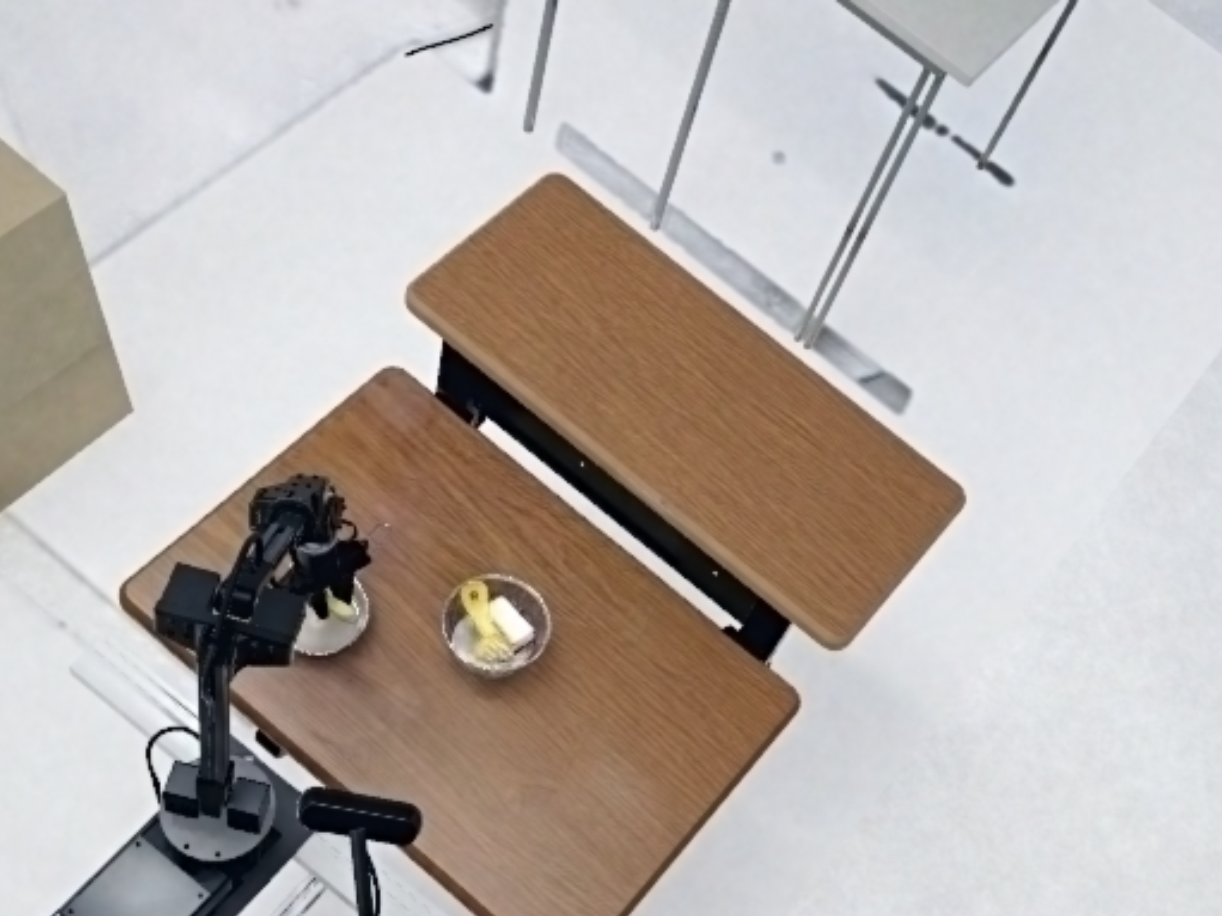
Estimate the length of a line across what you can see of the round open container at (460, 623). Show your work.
Physical size: about 11.3 cm
Edge pixels: (456, 587), (531, 662)
Apparent size = sqrt((531 - 456)^2 + (662 - 587)^2) = 106 px
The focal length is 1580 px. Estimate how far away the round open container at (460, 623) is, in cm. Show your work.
Depth = focal length * physical size / apparent size = 1580 * 11.3 / 106 = 168.4 cm
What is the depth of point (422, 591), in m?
1.68
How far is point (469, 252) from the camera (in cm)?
172.9
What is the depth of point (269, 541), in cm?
130.5
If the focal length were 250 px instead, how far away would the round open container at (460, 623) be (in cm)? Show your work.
Depth = focal length * physical size / apparent size = 250 * 11.3 / 106 = 26.7 cm
